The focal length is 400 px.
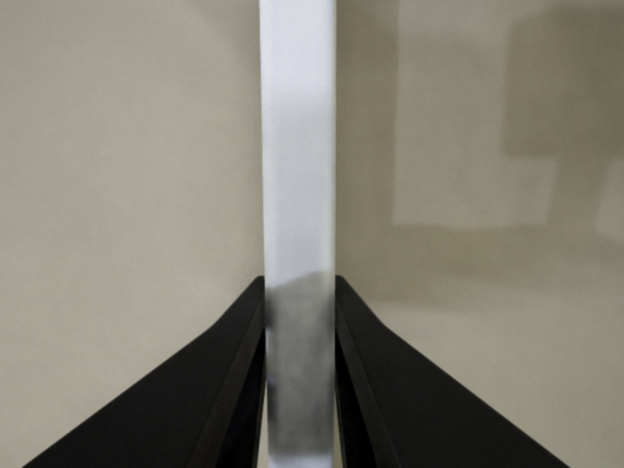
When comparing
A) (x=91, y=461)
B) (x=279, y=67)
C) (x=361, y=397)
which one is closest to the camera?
(x=91, y=461)

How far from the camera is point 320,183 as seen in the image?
0.306ft

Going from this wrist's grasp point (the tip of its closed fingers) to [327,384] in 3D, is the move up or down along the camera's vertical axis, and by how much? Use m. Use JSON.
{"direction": "down", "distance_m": 0.021}

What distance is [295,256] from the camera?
9.5 centimetres

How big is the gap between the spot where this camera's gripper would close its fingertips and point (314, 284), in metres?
0.021

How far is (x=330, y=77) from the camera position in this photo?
9.1 centimetres

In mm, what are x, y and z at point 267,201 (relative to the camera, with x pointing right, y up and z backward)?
(-10, 8, -94)

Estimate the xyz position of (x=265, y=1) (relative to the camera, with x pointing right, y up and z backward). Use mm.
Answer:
(-10, 52, -88)

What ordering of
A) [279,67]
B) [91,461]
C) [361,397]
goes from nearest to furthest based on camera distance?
[91,461] → [361,397] → [279,67]

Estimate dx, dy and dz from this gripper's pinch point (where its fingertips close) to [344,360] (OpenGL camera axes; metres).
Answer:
(0.012, -0.015, 0.015)

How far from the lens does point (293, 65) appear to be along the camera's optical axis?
90mm

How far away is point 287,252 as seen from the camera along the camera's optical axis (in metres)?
0.095

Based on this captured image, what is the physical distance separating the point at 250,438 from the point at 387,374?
4.6 cm

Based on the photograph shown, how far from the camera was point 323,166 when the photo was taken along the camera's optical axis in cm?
9.3

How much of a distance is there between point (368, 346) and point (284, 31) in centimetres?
7.0

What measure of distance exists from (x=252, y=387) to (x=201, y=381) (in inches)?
1.58

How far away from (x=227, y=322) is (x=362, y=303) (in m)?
0.030

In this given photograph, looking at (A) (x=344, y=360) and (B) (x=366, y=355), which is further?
(A) (x=344, y=360)

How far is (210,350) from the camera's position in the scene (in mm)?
69

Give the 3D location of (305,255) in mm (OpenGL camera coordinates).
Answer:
(-1, -5, -95)

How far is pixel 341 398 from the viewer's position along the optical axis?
0.095 metres

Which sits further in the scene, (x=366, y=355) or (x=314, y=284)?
(x=314, y=284)

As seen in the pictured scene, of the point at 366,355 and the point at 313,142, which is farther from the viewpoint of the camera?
the point at 313,142

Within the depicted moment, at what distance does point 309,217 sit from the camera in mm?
94

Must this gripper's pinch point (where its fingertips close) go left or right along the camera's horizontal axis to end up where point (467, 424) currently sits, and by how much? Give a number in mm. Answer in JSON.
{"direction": "right", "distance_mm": 23}
